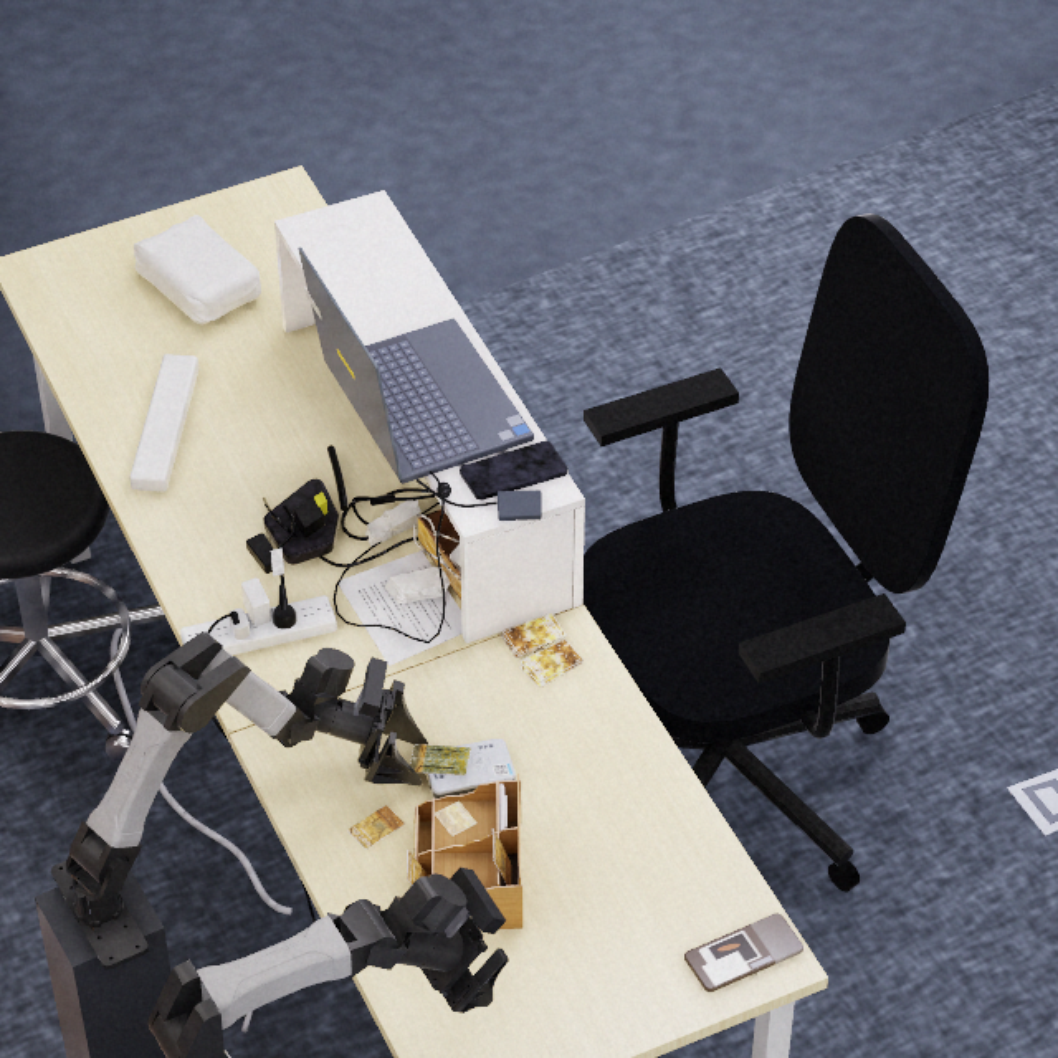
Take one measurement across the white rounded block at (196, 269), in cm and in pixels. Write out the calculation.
True size: about 14.6 cm
Edges: (170, 299), (224, 239)
Apparent size = sqrt((224 - 170)^2 + (299 - 239)^2) = 81 px
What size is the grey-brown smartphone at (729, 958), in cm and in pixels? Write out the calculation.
True size: about 16.0 cm
Edges: (694, 974), (793, 930)
Apparent size = sqrt((793 - 694)^2 + (974 - 930)^2) = 108 px
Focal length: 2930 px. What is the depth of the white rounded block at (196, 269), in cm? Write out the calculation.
Depth = focal length * true size / apparent size = 2930 * 14.6 / 81 = 528.1 cm
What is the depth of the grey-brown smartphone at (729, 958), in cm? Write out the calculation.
Depth = focal length * true size / apparent size = 2930 * 16.0 / 108 = 434.1 cm
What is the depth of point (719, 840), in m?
4.27
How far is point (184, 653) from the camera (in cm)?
403.0
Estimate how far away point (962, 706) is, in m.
5.42
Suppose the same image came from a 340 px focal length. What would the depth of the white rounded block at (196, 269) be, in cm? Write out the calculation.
Depth = focal length * true size / apparent size = 340 * 14.6 / 81 = 61.3 cm
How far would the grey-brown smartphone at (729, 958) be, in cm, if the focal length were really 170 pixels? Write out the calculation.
Depth = focal length * true size / apparent size = 170 * 16.0 / 108 = 25.2 cm
